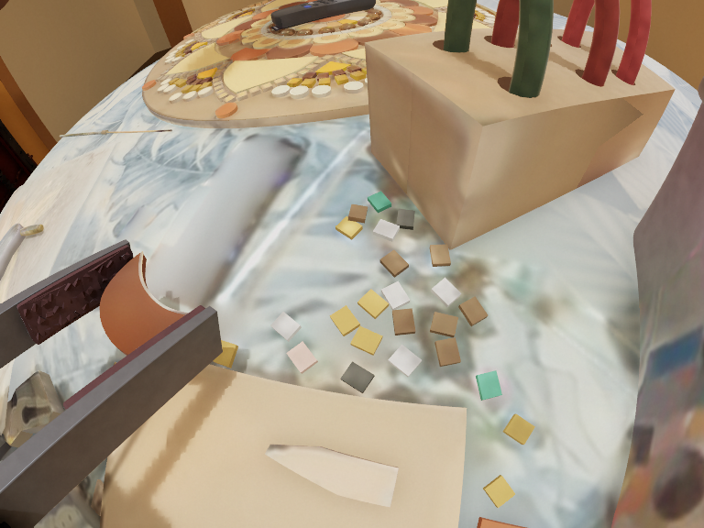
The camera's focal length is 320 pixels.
- Euclidean the pliers at column 602, row 18–the white mosaic tile at column 390, row 293: 16.9 centimetres
- distance from camera to the pliers at column 602, row 18: 8.6 centimetres
- deeper of the peach tile shard at column 336, row 471 and the white mosaic tile at column 390, row 293: The white mosaic tile
- further back: point column 199, row 478 or point column 386, row 43: Point column 386, row 43
- Distance (point column 10, row 139, the peach tile shard at column 336, row 471): 73.9 centimetres
- point column 10, row 139 depth from viewpoint: 32.8 centimetres
